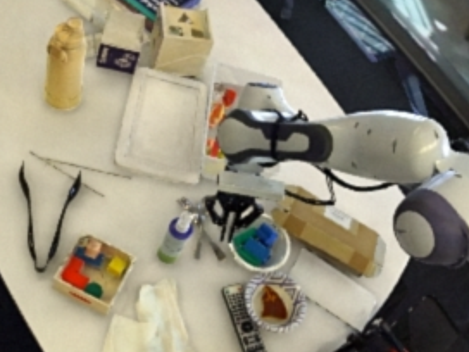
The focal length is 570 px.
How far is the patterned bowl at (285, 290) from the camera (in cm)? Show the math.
Real span ≈ 15.0 cm
Opposite edges: (251, 278), (298, 324)
Span in pixels = √((298 - 251)² + (324 - 278)²) = 66 px
Depth = focal length · real span / span in pixels = 570 · 15.0 / 66 = 129.5 cm
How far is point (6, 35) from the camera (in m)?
1.57
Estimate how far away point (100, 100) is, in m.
1.52
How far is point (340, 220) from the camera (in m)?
1.41
